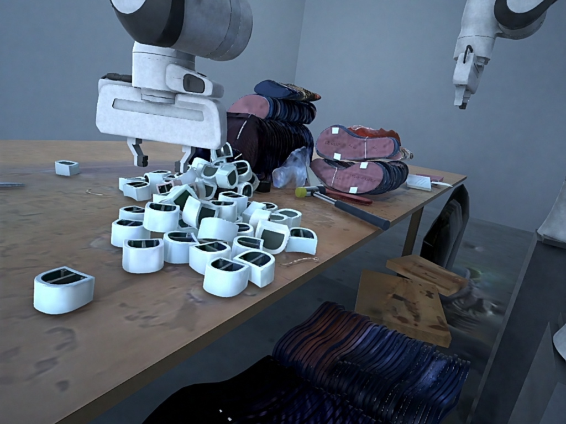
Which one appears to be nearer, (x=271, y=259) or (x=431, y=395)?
(x=271, y=259)

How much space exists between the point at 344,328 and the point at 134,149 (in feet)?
1.673

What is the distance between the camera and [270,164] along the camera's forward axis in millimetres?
997

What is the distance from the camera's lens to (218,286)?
0.381m

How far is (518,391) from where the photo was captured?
890mm

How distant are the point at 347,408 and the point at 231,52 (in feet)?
1.776

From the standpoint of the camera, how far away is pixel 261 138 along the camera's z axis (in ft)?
3.216

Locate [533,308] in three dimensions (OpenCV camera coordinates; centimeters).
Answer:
(62.0, 23.8, 84.2)

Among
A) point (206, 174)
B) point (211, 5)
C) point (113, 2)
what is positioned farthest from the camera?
point (206, 174)

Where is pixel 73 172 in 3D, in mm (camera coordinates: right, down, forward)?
(-498, -94, 810)

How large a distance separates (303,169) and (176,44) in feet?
2.060

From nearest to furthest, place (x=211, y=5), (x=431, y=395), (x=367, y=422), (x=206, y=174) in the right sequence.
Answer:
1. (x=211, y=5)
2. (x=367, y=422)
3. (x=431, y=395)
4. (x=206, y=174)

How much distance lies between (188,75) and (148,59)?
0.057 meters

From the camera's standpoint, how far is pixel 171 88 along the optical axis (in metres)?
0.481

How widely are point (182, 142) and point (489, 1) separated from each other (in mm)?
824

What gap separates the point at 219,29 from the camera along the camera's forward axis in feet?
1.352

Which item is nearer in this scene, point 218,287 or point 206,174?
point 218,287

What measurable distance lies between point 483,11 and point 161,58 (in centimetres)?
79.8

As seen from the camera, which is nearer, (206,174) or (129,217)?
(129,217)

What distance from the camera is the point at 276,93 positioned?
982 mm

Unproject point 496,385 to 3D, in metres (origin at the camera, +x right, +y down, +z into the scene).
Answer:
(0.575, 0.469, 0.918)

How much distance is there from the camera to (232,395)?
0.504m

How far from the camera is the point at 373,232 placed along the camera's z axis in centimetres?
70.3
